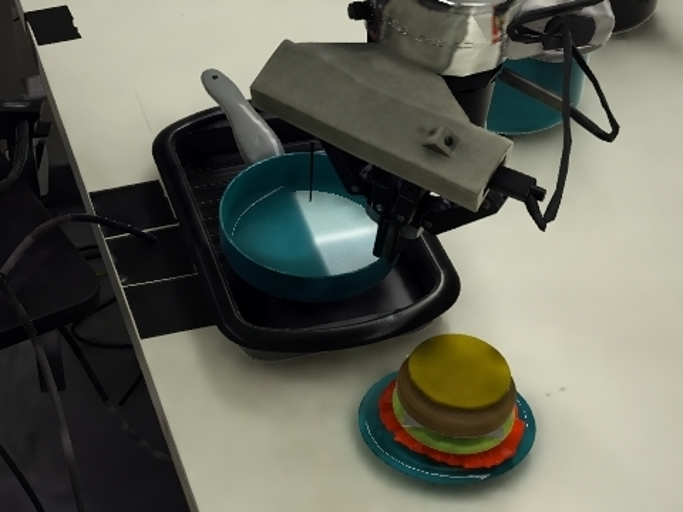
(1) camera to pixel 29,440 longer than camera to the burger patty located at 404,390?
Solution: Yes.
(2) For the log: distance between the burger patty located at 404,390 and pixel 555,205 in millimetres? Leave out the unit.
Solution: 165
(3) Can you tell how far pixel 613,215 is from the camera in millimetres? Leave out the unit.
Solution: 1129
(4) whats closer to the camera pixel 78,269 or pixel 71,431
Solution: pixel 78,269
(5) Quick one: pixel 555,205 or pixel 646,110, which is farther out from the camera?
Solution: pixel 646,110
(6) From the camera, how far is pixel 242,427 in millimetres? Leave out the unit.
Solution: 973
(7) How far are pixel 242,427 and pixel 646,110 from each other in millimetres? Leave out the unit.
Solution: 428
